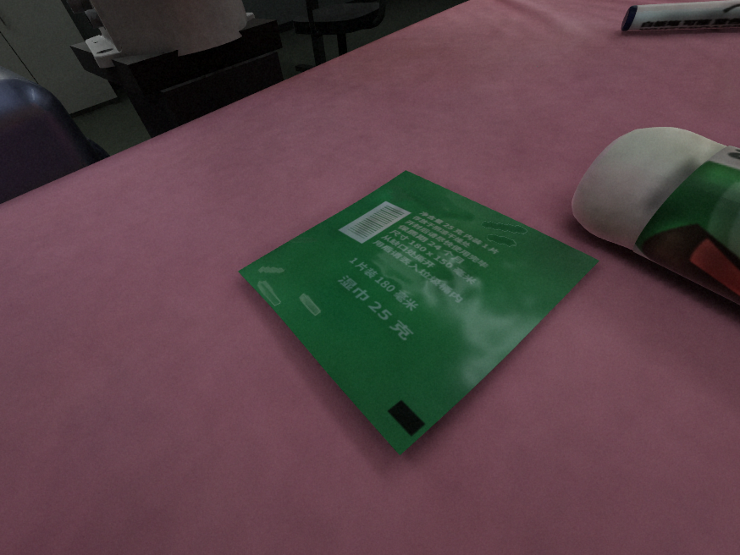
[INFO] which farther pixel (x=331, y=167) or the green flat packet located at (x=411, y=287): pixel (x=331, y=167)
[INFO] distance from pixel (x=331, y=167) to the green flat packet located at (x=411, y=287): 4.0 inches
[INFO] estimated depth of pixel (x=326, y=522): 2.7 inches
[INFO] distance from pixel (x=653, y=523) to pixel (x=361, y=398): 2.6 inches
